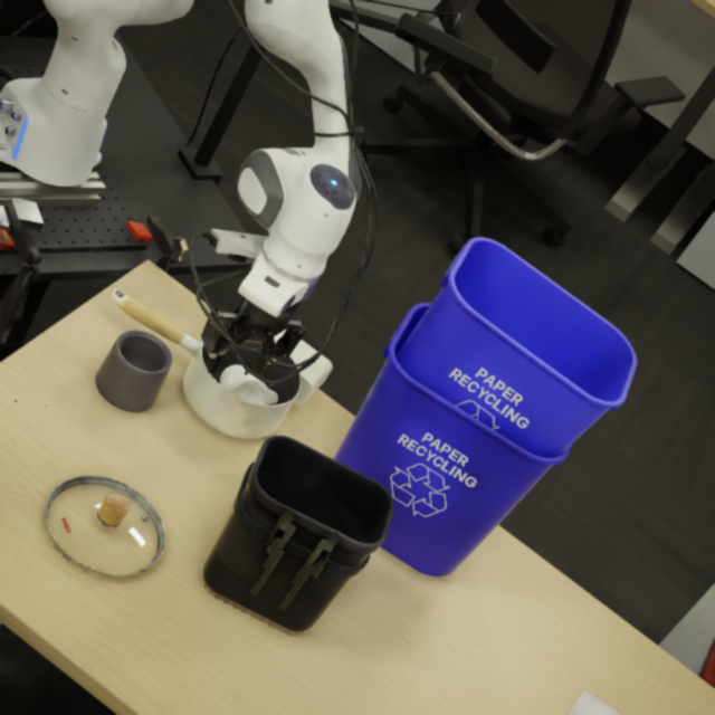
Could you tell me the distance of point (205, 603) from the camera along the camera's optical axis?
86.64 inches

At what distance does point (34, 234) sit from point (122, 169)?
299 millimetres

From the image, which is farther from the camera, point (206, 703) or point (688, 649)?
point (688, 649)

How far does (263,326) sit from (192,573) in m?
0.351

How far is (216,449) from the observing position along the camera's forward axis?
2422 mm

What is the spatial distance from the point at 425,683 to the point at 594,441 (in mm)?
1988

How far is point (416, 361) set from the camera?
224.1 centimetres

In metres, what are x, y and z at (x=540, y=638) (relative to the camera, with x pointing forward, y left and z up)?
(2.444, -0.270, -0.415)

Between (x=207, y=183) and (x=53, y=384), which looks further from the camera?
(x=207, y=183)

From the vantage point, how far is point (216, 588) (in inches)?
86.44

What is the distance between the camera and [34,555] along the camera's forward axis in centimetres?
212.9

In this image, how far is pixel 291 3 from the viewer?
214.2 cm

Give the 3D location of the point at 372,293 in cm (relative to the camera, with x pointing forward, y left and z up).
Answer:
(421.2, -3.8, 16.4)

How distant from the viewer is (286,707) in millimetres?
2137

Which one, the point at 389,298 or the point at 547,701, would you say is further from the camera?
the point at 389,298

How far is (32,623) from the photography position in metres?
2.052

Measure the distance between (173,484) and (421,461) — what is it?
351 millimetres

